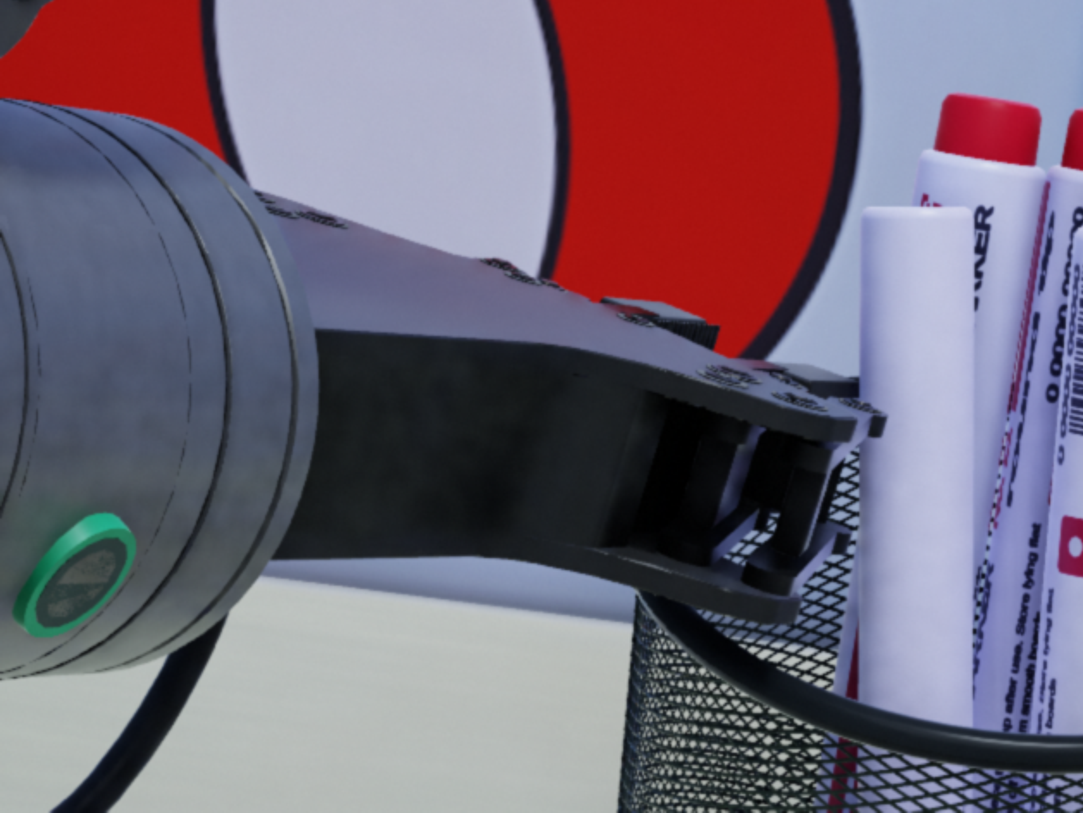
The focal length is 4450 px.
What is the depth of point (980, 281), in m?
0.574
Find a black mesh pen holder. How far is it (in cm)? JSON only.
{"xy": [742, 674], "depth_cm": 52.4}
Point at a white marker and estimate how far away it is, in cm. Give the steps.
Position in the image: (894, 310)
Edges: (859, 466), (972, 466)
Span in the image = 972 - 859 = 113 px
Actual span ≈ 1.4 cm
Depth = focal length × actual span / span in the image = 4450 × 1.4 / 113 = 55.1 cm
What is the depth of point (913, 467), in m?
0.561
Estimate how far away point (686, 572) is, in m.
0.501
